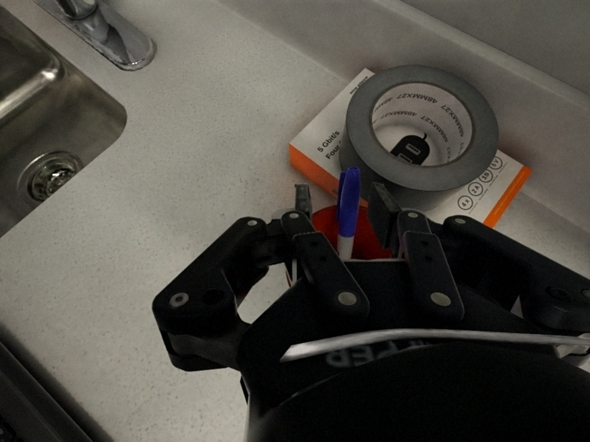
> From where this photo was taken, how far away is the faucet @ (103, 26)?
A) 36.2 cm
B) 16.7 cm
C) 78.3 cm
A
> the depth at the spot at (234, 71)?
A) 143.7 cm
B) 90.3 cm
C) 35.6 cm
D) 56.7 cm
C
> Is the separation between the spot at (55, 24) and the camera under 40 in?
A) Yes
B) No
A
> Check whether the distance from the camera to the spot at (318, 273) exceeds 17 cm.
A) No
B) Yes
A
